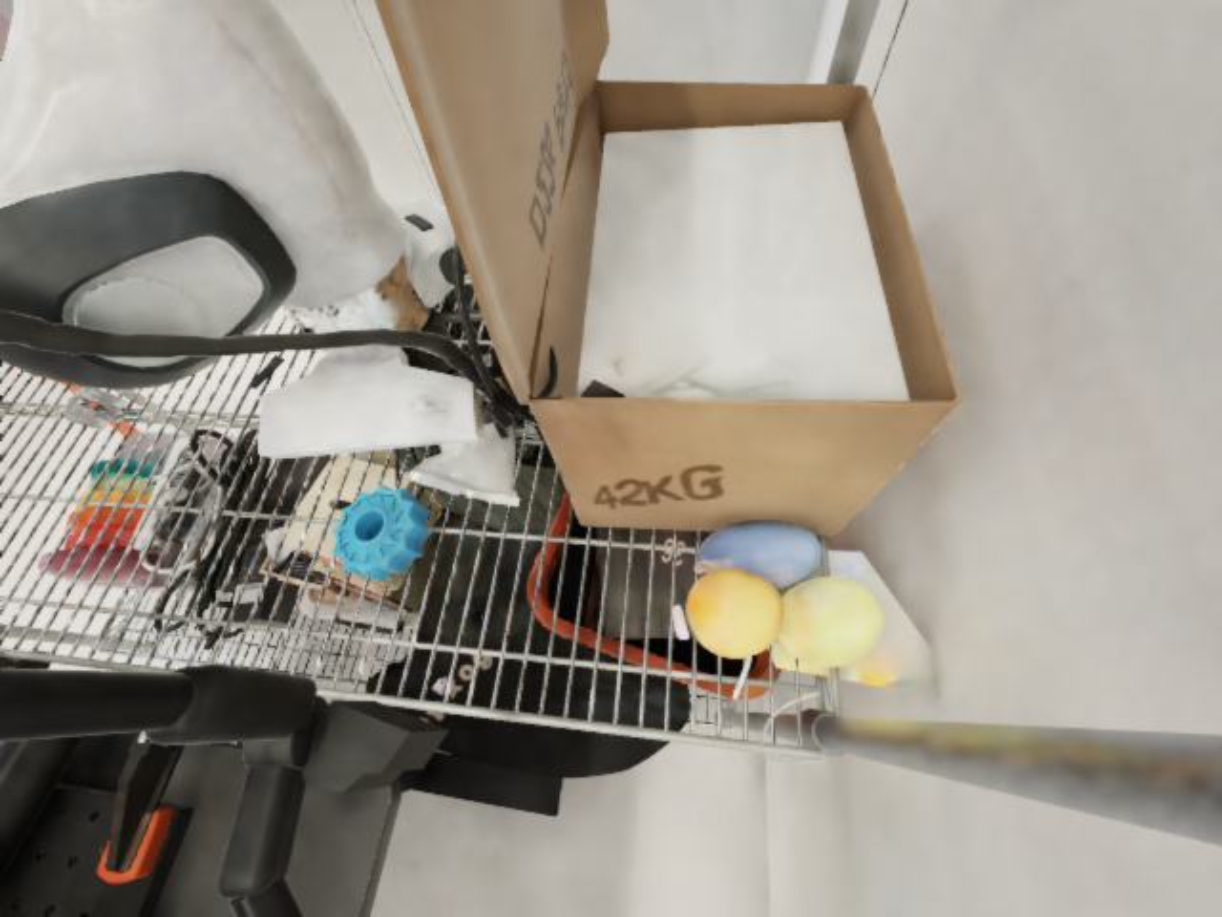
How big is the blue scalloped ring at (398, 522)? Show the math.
Actual span ≈ 8.0 cm
Edge pixels: (365, 576), (397, 489)
Span in the image = √((397 - 365)² + (576 - 489)²) = 93 px
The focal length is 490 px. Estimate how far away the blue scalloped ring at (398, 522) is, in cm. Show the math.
Distance from the camera = focal length × actual span / span in the image = 490 × 8.0 / 93 = 42.2 cm
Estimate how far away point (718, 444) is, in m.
0.30
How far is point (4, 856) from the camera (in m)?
0.32
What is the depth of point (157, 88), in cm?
17.7
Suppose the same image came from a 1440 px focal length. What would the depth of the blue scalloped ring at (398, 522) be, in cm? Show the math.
Distance from the camera = focal length × actual span / span in the image = 1440 × 8.0 / 93 = 123.9 cm
